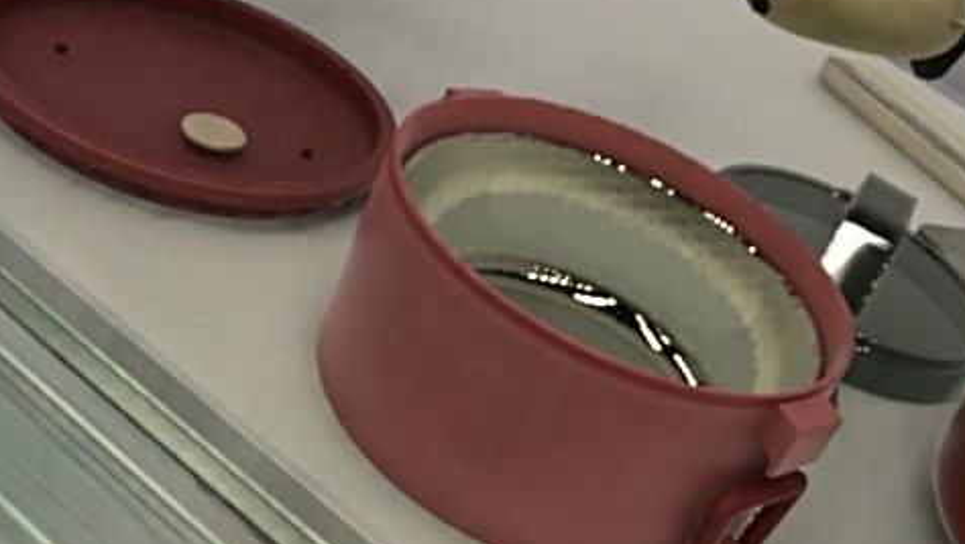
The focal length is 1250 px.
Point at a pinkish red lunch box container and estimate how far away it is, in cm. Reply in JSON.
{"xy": [646, 373], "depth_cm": 29.9}
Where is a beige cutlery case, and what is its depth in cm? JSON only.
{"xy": [886, 98], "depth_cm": 76.4}
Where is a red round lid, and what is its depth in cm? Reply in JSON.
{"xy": [110, 49], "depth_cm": 44.6}
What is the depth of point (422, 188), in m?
0.379
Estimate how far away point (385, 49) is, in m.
0.555
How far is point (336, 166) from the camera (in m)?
0.449
